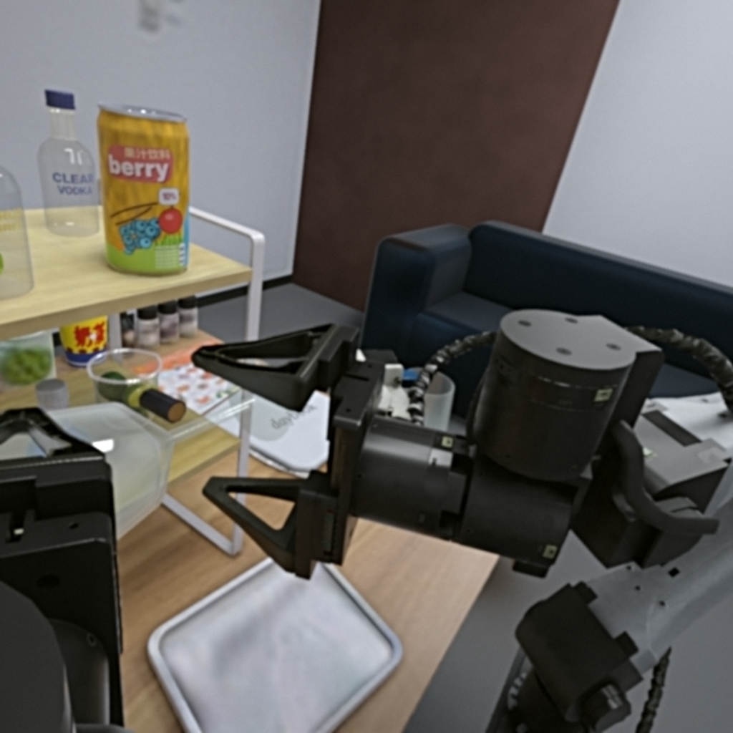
<question>distance from camera to the printed can? I need it in millimetres. Tell me briefly.</question>
<answer>312 millimetres or so.</answer>
<question>Length of the printed can (longest side)? I need it in millimetres. Tell me briefly.</question>
<answer>109 millimetres, roughly.</answer>
<question>Find the distance between the small clear bottle at pixel (57, 158) and the camera. I need it in millimetres. Tell me briefly.</question>
<answer>Somewhere near 368 millimetres.</answer>
